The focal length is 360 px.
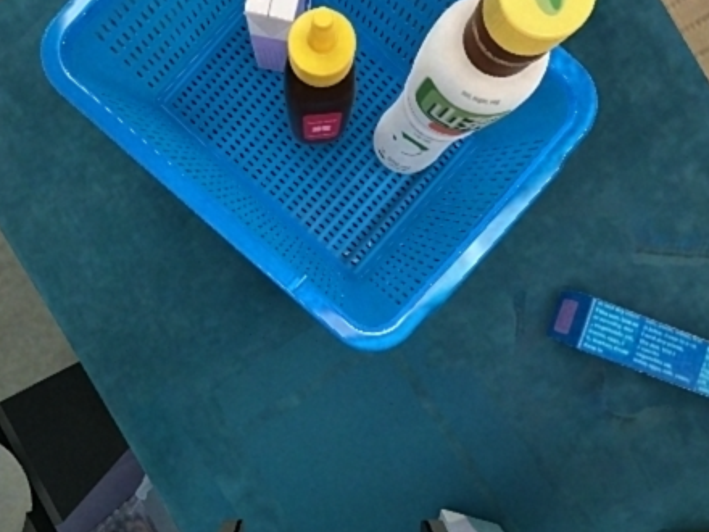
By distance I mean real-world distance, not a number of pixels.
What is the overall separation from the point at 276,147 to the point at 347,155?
0.07 metres

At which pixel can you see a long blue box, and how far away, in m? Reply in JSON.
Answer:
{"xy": [653, 344], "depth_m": 0.372}

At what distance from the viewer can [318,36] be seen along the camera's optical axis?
190 mm

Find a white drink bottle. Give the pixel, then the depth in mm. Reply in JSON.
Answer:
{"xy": [471, 84], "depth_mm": 186}

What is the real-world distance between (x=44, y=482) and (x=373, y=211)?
0.44 meters

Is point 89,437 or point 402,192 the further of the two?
point 89,437

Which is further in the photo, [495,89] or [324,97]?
[324,97]

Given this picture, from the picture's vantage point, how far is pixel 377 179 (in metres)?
0.37

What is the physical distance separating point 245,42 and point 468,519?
53.2 cm

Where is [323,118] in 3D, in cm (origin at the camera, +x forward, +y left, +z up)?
(27.2, 2.7, 11.7)

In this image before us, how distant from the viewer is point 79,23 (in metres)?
0.23

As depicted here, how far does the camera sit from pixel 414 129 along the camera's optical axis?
10.27 inches

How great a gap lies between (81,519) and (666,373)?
75.9cm

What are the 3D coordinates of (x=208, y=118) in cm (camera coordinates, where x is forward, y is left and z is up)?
(33.9, 15.0, 15.1)

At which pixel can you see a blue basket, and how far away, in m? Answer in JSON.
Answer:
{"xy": [537, 126], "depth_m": 0.312}

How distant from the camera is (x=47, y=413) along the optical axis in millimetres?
388

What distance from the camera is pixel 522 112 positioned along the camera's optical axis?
321 mm

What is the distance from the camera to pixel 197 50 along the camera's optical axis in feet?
1.08

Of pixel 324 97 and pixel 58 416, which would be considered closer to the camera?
pixel 324 97

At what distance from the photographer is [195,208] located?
0.818 ft
